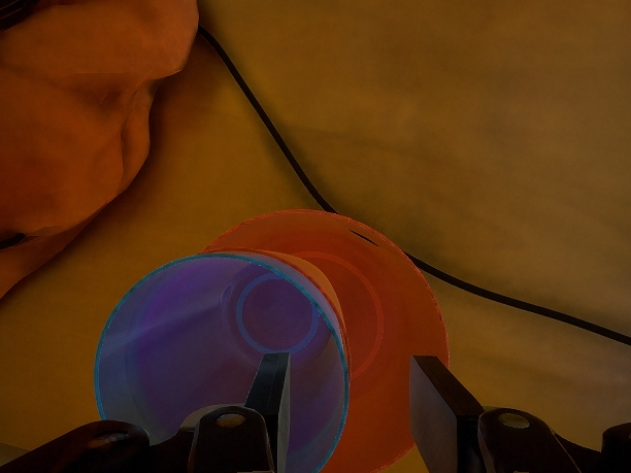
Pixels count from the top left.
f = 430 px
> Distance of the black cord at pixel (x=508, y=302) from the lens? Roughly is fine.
approx. 18 centimetres
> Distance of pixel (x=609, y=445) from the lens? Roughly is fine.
approx. 7 centimetres
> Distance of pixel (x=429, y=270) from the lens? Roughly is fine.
approx. 19 centimetres
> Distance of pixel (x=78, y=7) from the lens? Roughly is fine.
approx. 18 centimetres
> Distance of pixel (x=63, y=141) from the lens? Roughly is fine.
approx. 18 centimetres
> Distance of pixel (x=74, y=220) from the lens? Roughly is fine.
approx. 21 centimetres
